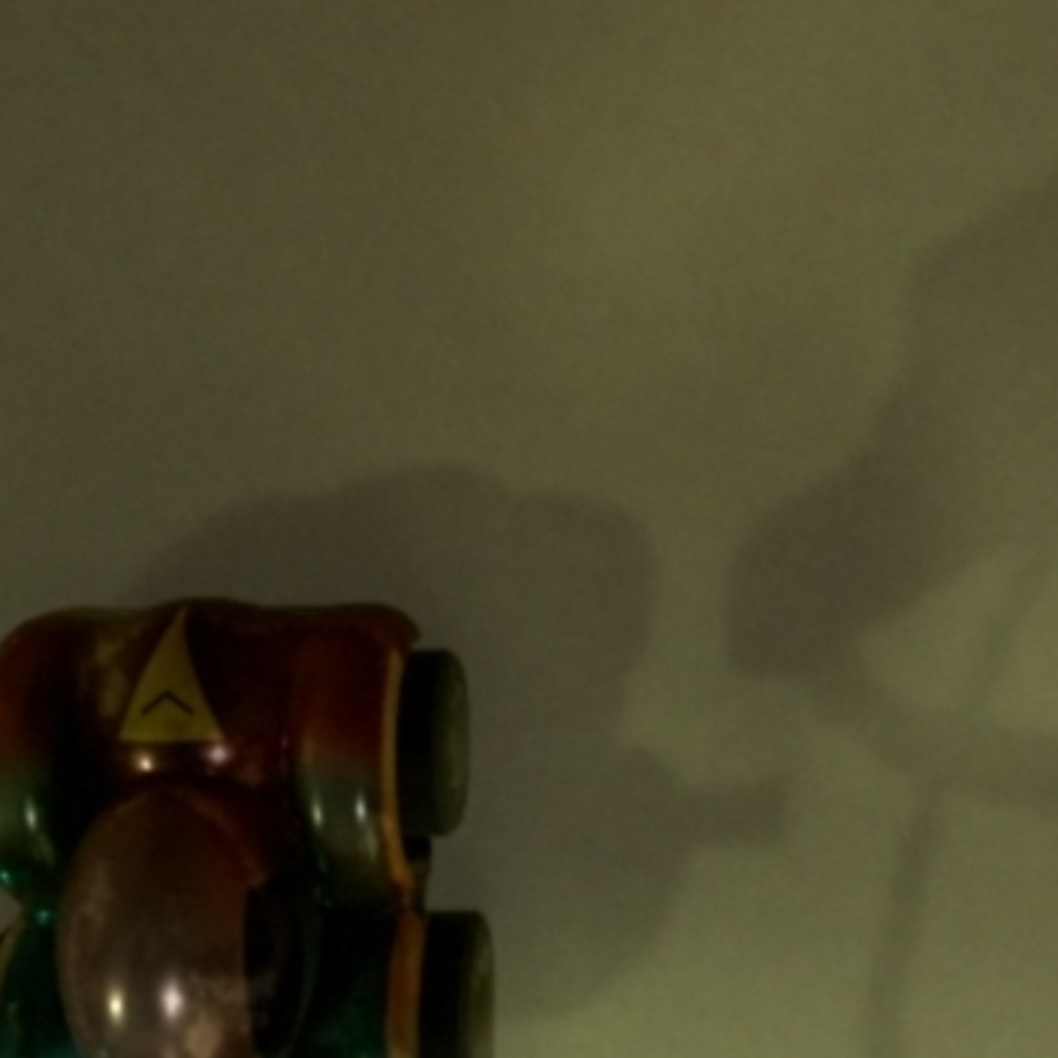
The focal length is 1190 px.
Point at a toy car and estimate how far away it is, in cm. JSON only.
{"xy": [161, 875], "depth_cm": 12.9}
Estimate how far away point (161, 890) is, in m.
0.128
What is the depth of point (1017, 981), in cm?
17.7
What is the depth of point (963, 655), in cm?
16.9
